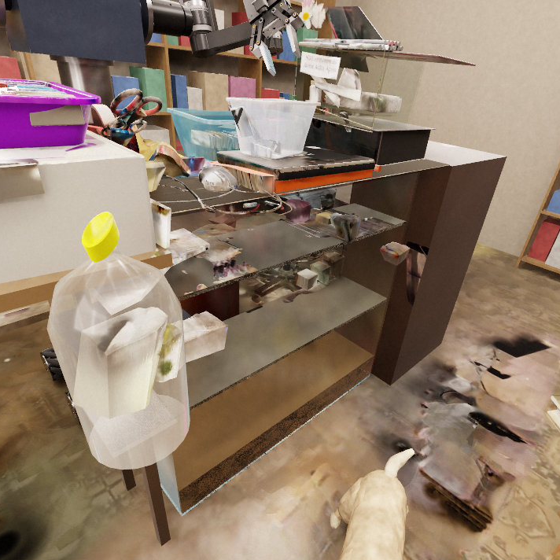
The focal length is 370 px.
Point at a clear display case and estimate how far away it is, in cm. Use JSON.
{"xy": [389, 95], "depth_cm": 102.1}
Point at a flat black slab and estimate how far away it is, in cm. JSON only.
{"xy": [287, 167], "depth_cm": 79.0}
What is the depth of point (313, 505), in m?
1.309
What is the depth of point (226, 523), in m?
1.229
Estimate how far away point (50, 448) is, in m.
1.395
